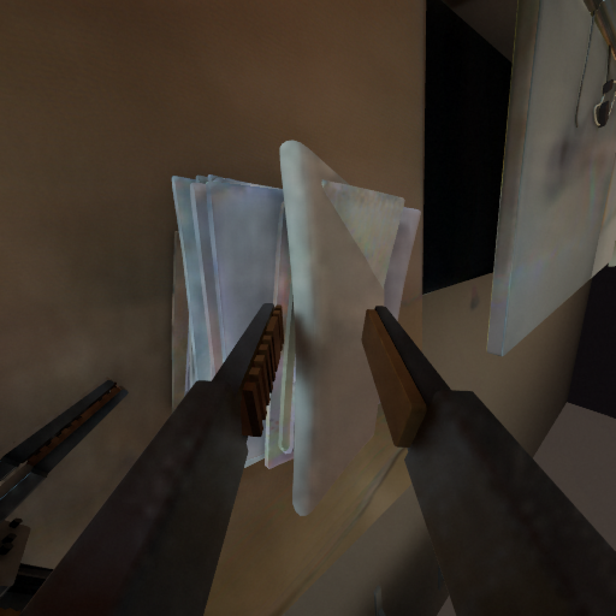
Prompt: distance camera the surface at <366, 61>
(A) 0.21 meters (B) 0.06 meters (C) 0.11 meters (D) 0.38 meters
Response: (A)

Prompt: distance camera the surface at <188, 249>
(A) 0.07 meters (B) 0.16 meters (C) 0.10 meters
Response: (C)

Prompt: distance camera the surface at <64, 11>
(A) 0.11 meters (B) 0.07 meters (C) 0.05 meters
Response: (A)

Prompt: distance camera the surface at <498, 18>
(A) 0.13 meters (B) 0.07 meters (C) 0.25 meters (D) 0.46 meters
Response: (D)

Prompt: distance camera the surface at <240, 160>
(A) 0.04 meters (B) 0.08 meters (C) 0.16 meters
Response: (C)

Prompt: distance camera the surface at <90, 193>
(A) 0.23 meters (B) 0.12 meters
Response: (B)

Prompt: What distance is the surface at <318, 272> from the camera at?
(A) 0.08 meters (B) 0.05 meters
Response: (A)

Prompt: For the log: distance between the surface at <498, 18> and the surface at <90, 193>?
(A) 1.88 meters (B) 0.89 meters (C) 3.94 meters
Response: (B)

